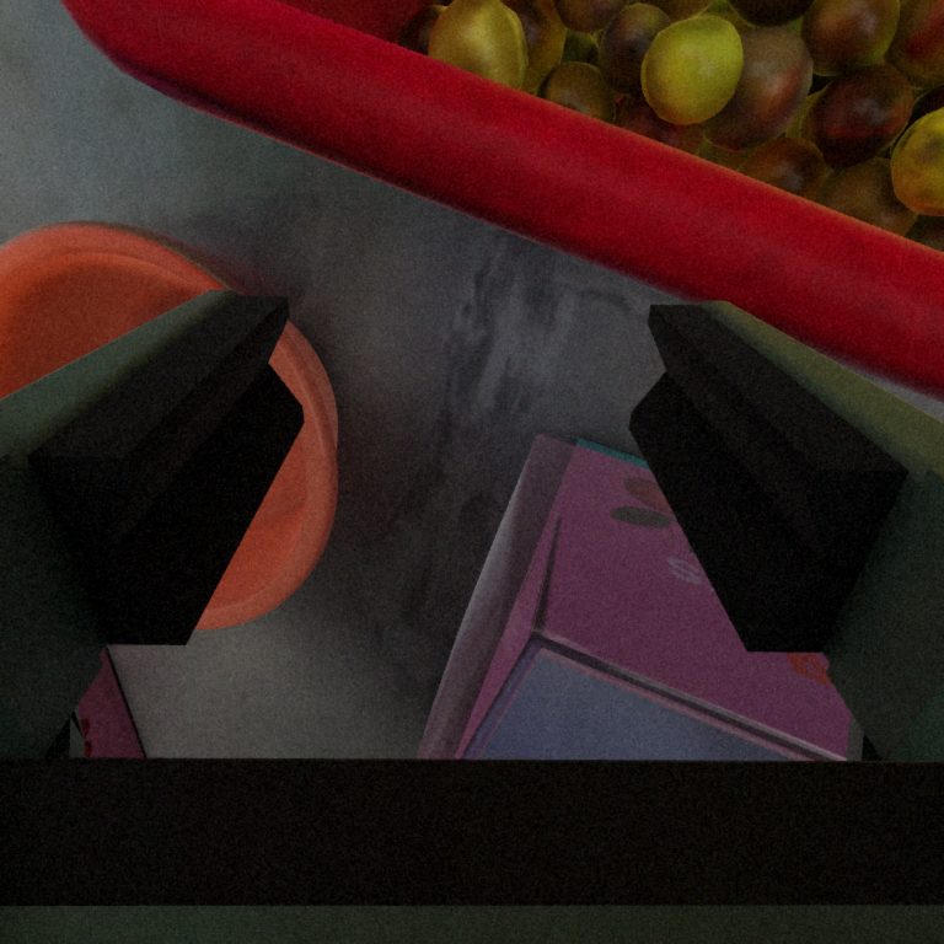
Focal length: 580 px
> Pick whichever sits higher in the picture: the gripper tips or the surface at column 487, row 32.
In the picture, the surface at column 487, row 32 appears higher than the gripper tips.
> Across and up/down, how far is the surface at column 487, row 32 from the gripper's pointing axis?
The alignment correction needed for the surface at column 487, row 32 in the end effector's frame is 0.7 cm to the right and 5.9 cm up.
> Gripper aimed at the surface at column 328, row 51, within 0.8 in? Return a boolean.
false
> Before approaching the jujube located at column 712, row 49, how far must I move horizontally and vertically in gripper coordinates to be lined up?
Move 7.6 cm to the right and 5.3 cm up.
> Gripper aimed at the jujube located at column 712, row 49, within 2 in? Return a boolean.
false
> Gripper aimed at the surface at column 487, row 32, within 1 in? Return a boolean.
false
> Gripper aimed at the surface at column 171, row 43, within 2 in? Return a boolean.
false
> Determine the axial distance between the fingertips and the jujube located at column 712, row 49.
The jujube located at column 712, row 49: 12.6 cm.
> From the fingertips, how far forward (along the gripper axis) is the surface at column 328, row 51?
That'd be 5.0 cm.
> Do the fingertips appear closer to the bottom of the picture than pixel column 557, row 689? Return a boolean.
False.
